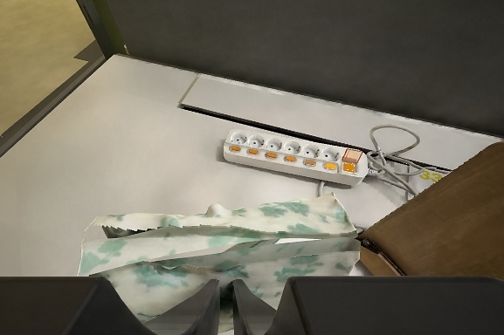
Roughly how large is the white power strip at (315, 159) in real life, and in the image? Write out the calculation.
Real size: about 34.0 cm
Endpoints: (224, 142), (377, 171)
Size in pixels = sqrt((377 - 224)^2 + (171 - 142)^2) = 156 px
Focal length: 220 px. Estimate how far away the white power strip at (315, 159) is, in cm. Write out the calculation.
Distance from the camera = focal length * real size / size in pixels = 220 * 34.0 / 156 = 47.9 cm
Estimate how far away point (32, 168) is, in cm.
52.9
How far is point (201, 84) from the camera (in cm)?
68.9
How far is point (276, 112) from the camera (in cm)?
62.1
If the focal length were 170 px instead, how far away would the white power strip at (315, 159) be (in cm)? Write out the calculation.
Distance from the camera = focal length * real size / size in pixels = 170 * 34.0 / 156 = 37.1 cm
